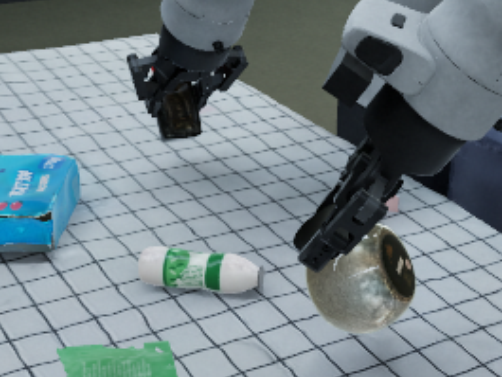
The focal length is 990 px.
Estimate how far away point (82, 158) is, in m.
1.22
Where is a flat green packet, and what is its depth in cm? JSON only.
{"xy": [116, 368], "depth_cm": 82.9}
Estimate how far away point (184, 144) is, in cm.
127.4
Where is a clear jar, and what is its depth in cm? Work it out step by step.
Location: (372, 305)
Opposite edges: (318, 314), (410, 258)
Apparent size = √((410 - 318)² + (314 - 258)²) = 108 px
True size ≈ 9.4 cm
Depth = focal length × true size / apparent size = 990 × 9.4 / 108 = 86.2 cm
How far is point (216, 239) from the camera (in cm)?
104.8
